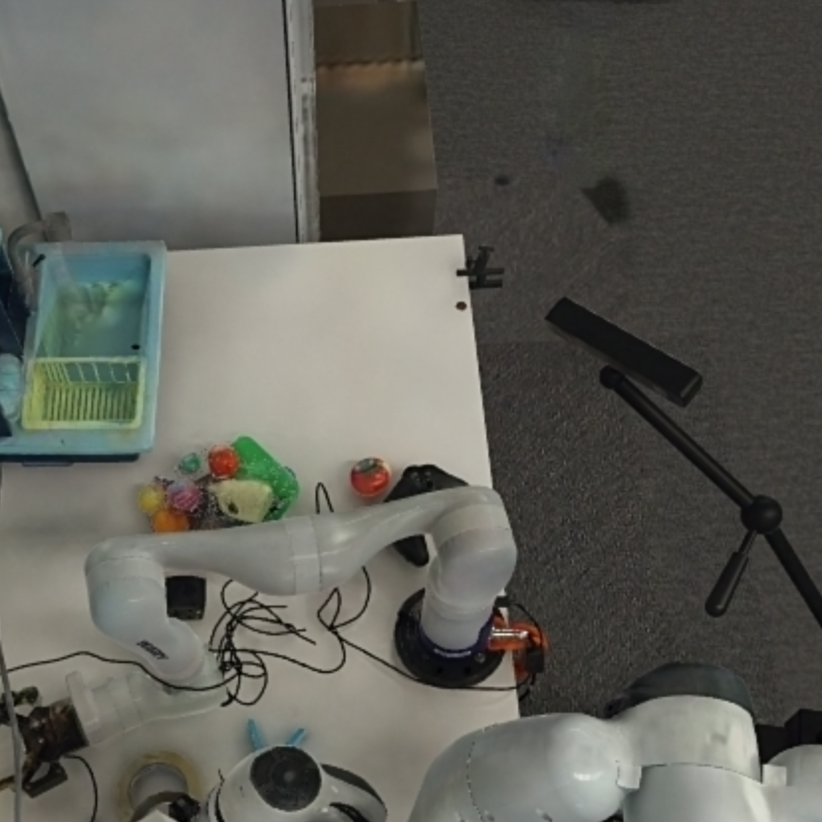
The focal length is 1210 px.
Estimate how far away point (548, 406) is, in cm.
276.9
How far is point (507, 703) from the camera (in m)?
1.688
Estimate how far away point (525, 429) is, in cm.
274.5
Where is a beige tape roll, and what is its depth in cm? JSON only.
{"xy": [124, 783], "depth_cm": 164.8}
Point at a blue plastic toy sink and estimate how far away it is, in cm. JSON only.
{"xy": [78, 316], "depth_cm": 202.9}
